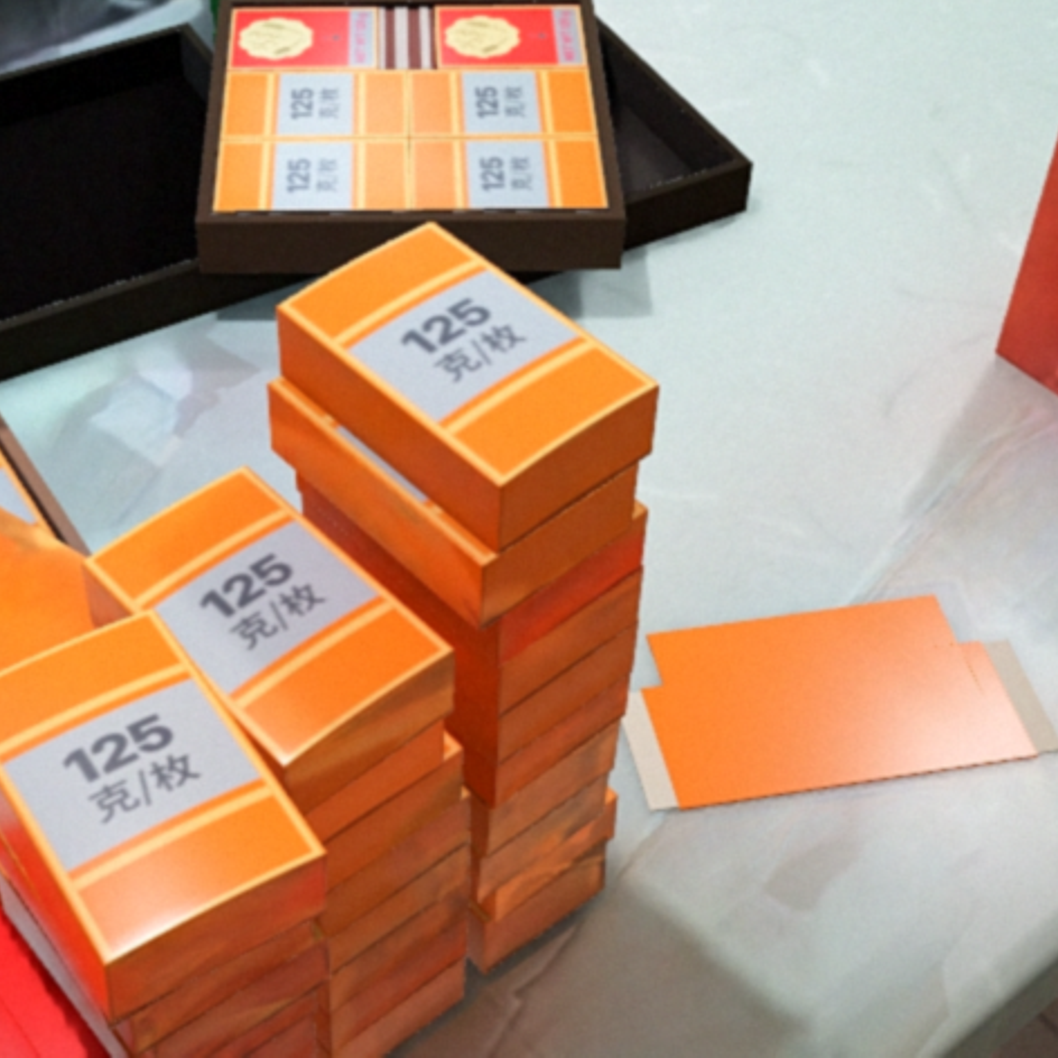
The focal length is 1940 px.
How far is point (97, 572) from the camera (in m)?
0.901
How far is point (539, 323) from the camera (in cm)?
88.9
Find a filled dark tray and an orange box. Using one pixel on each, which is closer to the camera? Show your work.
Filled dark tray: pixel (216, 247), depth: about 151.2 cm
Orange box: pixel (326, 465), depth: about 91.8 cm
Compare the depths: 91.8 < 151.2
Answer: orange box
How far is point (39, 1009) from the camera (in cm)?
88.5
